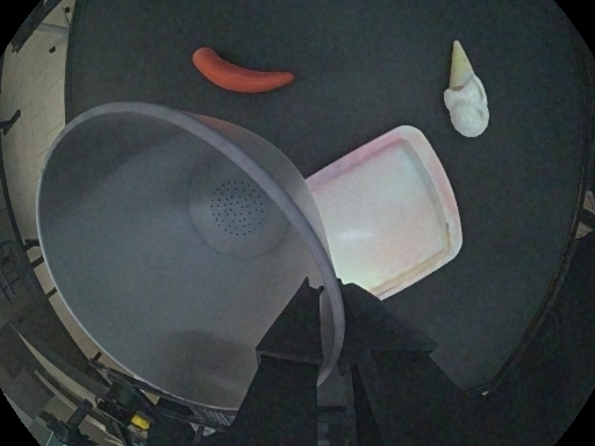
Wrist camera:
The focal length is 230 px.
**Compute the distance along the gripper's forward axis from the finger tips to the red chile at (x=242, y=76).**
approximately 12.6 cm

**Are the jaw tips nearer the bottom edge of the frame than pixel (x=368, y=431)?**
no

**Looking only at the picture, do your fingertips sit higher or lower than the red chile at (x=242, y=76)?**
lower

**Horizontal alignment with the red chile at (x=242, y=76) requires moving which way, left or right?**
left

